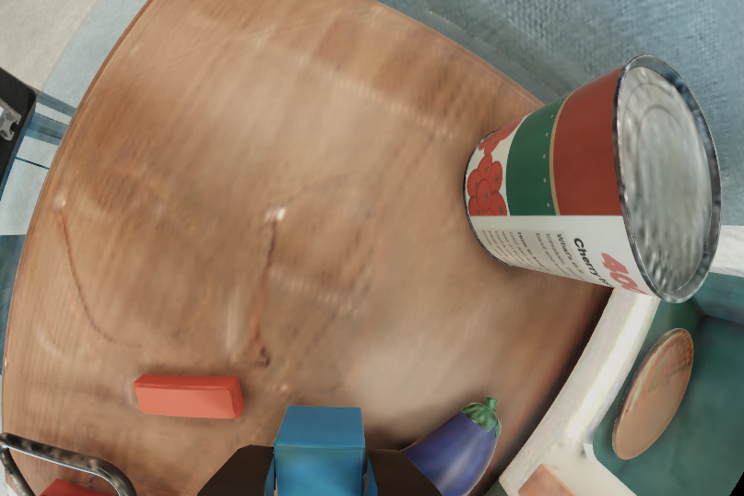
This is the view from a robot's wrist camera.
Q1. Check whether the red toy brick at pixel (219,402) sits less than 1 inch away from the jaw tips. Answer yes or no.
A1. no

